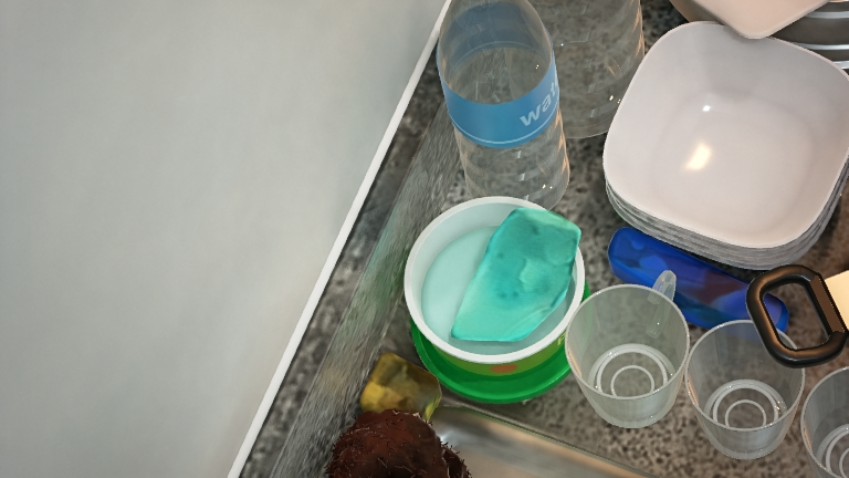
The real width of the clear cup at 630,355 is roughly 0.08 metres.
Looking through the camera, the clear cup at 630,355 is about 1.78 metres away.
